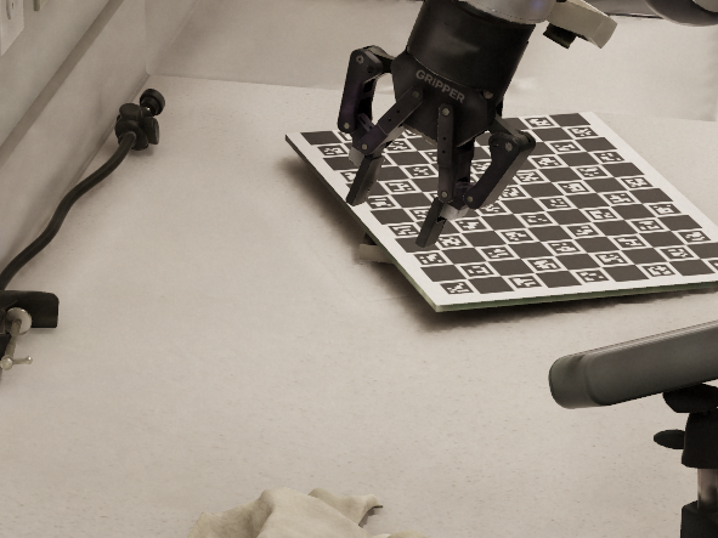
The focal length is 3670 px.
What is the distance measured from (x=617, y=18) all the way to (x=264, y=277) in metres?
0.69

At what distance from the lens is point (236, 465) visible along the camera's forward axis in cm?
275.6

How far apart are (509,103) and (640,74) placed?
147 mm

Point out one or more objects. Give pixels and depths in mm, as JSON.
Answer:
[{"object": "black flexible strip", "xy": [131, 134], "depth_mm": 3272}]

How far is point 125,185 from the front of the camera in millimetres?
3229

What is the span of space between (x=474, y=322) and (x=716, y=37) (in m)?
0.69

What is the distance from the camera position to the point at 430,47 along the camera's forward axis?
2.43m

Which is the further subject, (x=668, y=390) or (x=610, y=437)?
(x=610, y=437)

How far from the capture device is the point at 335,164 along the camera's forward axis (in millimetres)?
3212

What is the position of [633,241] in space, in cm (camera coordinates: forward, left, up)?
(310.0, -23.1, 2.4)

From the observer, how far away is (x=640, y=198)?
318.8 cm

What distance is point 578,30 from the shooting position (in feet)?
8.13

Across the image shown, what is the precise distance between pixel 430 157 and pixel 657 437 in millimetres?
1175

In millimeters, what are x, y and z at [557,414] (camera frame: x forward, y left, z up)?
(2836, -153, -113)

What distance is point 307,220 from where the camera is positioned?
10.379 feet

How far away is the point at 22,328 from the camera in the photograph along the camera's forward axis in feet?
9.65

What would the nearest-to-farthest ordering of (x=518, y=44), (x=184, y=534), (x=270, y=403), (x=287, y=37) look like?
(x=518, y=44)
(x=184, y=534)
(x=270, y=403)
(x=287, y=37)

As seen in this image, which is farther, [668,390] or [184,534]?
[184,534]
